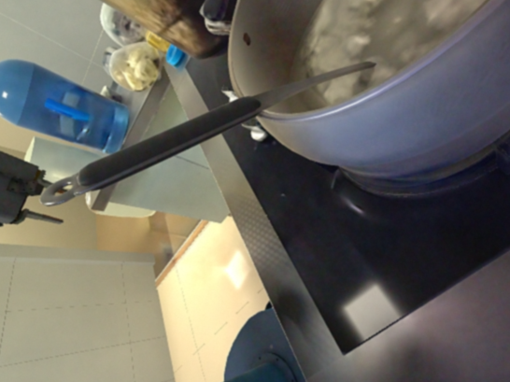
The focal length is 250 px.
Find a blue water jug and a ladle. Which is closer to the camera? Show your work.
Blue water jug: pixel (53, 104), depth ≈ 71.7 cm
Ladle: pixel (154, 148), depth ≈ 13.4 cm
Depths: 13.4 < 71.7
Closer: ladle
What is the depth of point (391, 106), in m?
0.114
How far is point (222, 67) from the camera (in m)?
0.519
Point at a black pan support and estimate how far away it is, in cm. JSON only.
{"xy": [502, 150], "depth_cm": 17.2}
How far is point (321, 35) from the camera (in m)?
0.235
